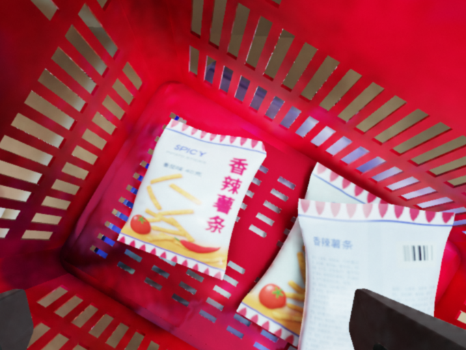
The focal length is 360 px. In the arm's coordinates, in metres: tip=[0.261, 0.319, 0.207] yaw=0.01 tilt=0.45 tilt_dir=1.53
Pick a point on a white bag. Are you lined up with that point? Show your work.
White bag: pixel (199, 208)
Spot straight below the gripper: (199, 257)
Gap right in the picture ≈ 0.000 m
Gap up in the picture ≈ 0.037 m
Picture right, in the arm's axes = (cos(yaw), sin(yaw)) = (cos(0.01), sin(0.01)) = (1.000, 0.010)
Picture up, in the arm's axes = (-sin(yaw), cos(yaw)) = (-0.010, 1.000)
Move = gap right * picture right + gap up * picture up = 0.000 * (1.000, 0.010) + 0.037 * (-0.010, 1.000) = (0.000, 0.037) m
Goal = tip + move = (0.261, 0.319) + (0.000, 0.037) = (0.261, 0.356) m
Distance to move = sqrt(0.000^2 + 0.037^2) = 0.037 m
Lined up (within 0.02 m)? 0.037 >= 0.02, so no
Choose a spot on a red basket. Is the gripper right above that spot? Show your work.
Red basket: pixel (425, 24)
Spot straight below the gripper: (199, 257)
Gap right in the picture ≈ 0.089 m
Gap up in the picture ≈ 0.101 m
Picture right, in the arm's axes = (cos(yaw), sin(yaw)) = (cos(0.01), sin(0.01)) = (1.000, 0.010)
Picture up, in the arm's axes = (-sin(yaw), cos(yaw)) = (-0.010, 1.000)
Move = gap right * picture right + gap up * picture up = 0.089 * (1.000, 0.010) + 0.101 * (-0.010, 1.000) = (0.088, 0.102) m
Goal = tip + move = (0.261, 0.319) + (0.088, 0.102) = (0.349, 0.421) m
Distance to move = sqrt(0.088^2 + 0.102^2) = 0.135 m
Lined up (within 0.02 m)? 0.135 >= 0.02, so no
